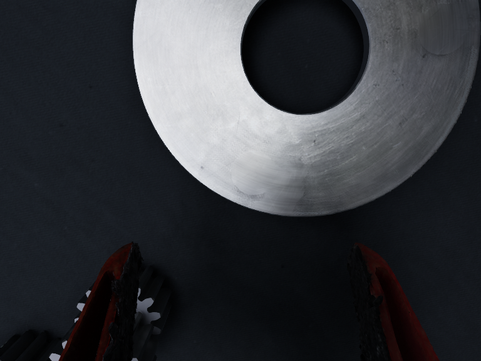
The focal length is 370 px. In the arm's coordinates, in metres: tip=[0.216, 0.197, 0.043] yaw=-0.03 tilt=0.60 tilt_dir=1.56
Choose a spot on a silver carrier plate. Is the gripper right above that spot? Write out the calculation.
Silver carrier plate: at (195, 44)
Spot straight below the gripper: (245, 202)
Offset right in the picture ≈ -0.020 m
Offset up in the picture ≈ 0.072 m
Picture right, in the arm's axes = (cos(yaw), sin(yaw)) = (cos(-0.03), sin(-0.03)) = (1.000, -0.030)
Picture up, in the arm's axes = (-sin(yaw), cos(yaw)) = (0.030, 1.000)
Move = offset right × picture right + offset up × picture up = -0.020 × (1.000, -0.030) + 0.072 × (0.030, 1.000) = (-0.018, 0.073) m
Target = tip + move = (0.216, 0.197) + (-0.018, 0.073) = (0.198, 0.270) m
Length of the move = √((-0.018)² + 0.073²) = 0.075 m
Lined up (within 0.02 m)? 0.075 ≥ 0.02, so no
